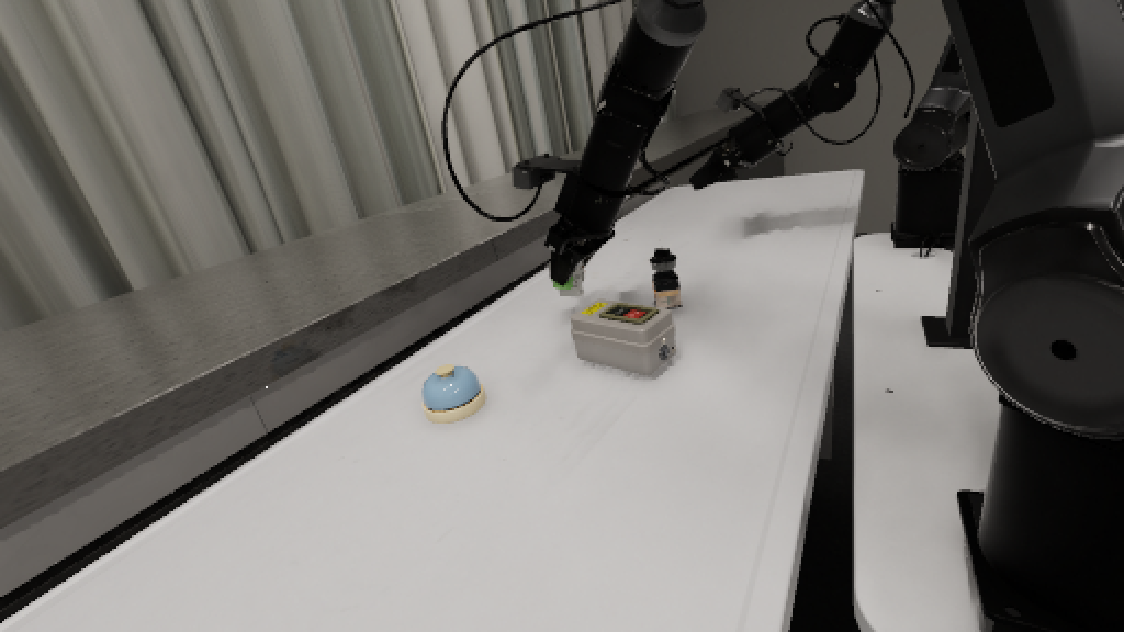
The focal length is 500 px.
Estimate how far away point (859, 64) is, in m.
0.662
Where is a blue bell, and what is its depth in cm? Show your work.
Pixel: (446, 402)
Edges: (423, 406), (478, 379)
Apparent span = sqrt((478 - 423)**2 + (406 - 379)**2) = 61 px
Actual span ~ 5.6 cm
Depth = focal length * actual span / apparent span = 500 * 5.6 / 61 = 45.9 cm
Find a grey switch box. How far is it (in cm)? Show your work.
Pixel: (655, 328)
Edges: (571, 329), (676, 344)
Apparent span = sqrt((676 - 571)**2 + (344 - 329)**2) = 106 px
Actual span ~ 10.6 cm
Depth = focal length * actual span / apparent span = 500 * 10.6 / 106 = 50.0 cm
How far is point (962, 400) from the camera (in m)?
0.380
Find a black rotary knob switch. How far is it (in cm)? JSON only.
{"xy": [661, 277], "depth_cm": 59.4}
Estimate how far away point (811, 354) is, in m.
0.457
